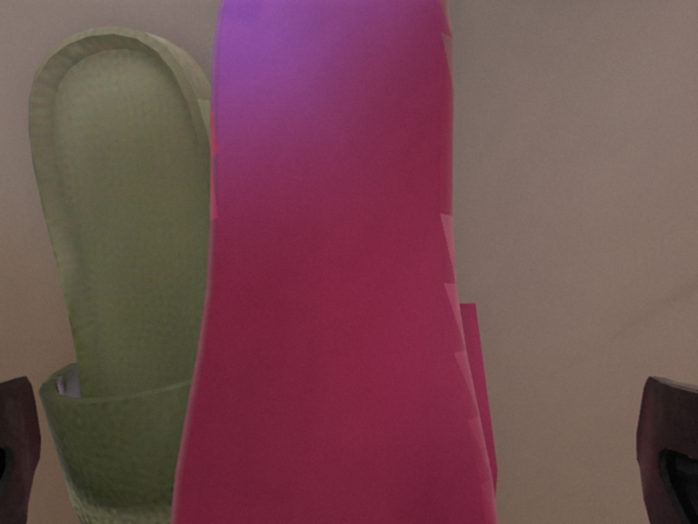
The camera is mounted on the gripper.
Q: At what distance from the camera does the spot at (129, 498) appear (cm)?
A: About 21.0 cm
Q: Estimate the distance from the camera to the spot at (26, 496). Report lengths in cm.
A: About 9.2 cm
Q: Straight-line distance, the spot at (368, 94) to the spot at (367, 29) (cm)?
A: About 2.0 cm
Q: For this image, determine the depth of the spot at (367, 29). Report lengths in cm.
A: About 18.3 cm
Q: depth of the spot at (309, 308)
Report lengths in cm.
A: About 17.4 cm
